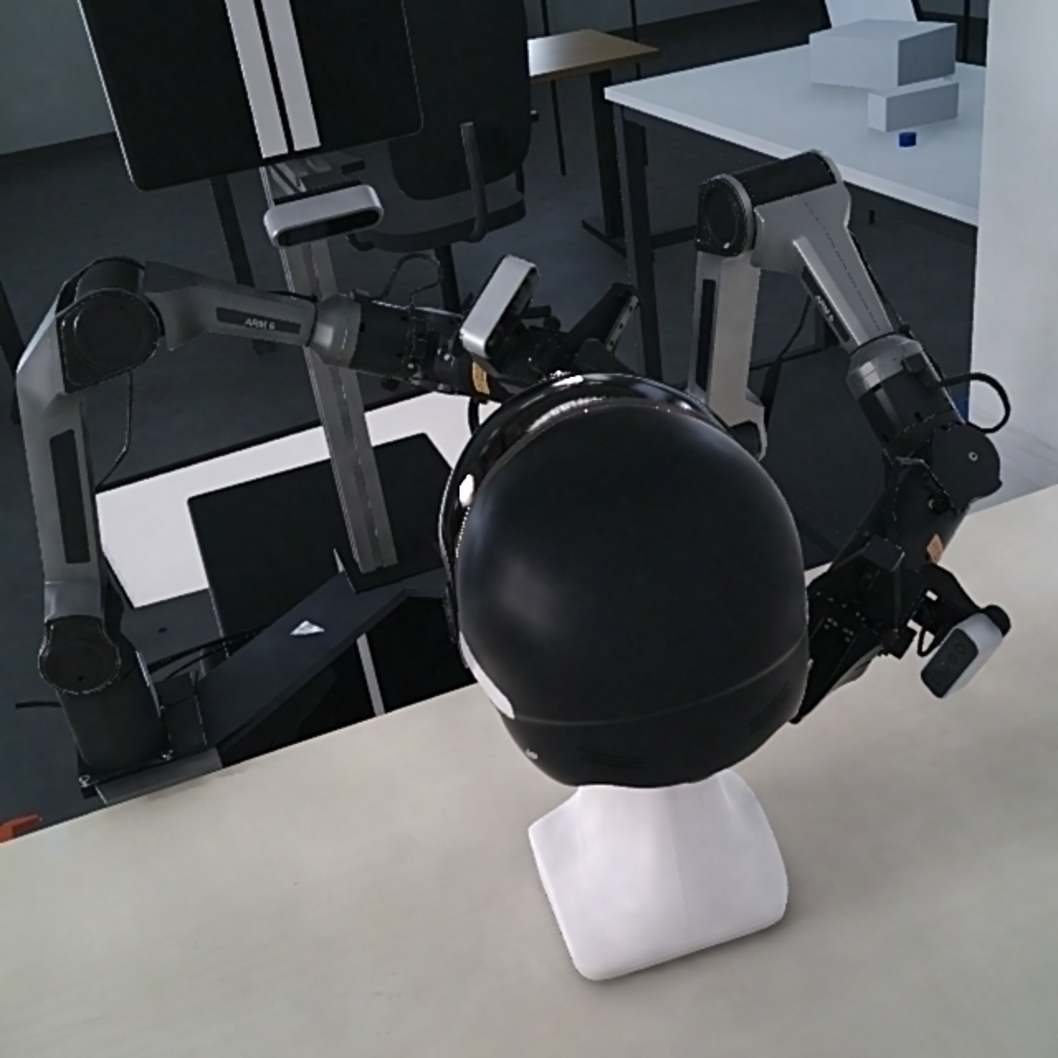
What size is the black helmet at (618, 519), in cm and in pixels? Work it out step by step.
Real span ≈ 25.0 cm
Opposite edges: (606, 370), (641, 788)
Span in pixels = √((641 − 606)² + (788 − 370)²) = 419 px
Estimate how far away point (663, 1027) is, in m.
0.79
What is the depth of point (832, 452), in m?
2.32
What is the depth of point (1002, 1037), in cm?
75.2
